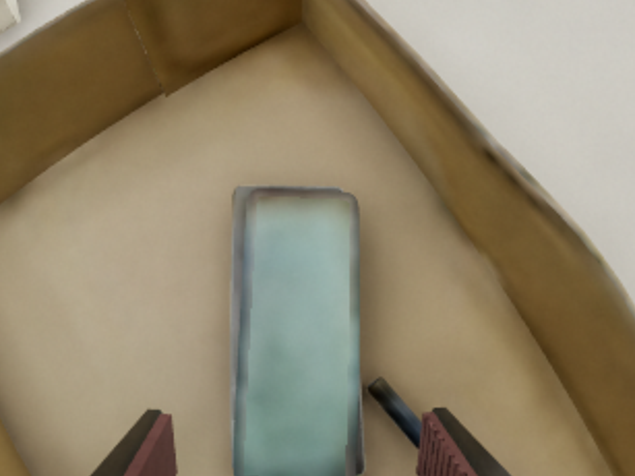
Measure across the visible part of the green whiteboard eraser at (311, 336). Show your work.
Physical size ≈ 4.5 cm
Edge pixels: (229, 336), (359, 336)
Size in pixels = 359 - 229 = 130 px
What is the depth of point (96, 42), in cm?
16.6
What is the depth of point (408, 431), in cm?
16.5
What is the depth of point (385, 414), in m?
0.174
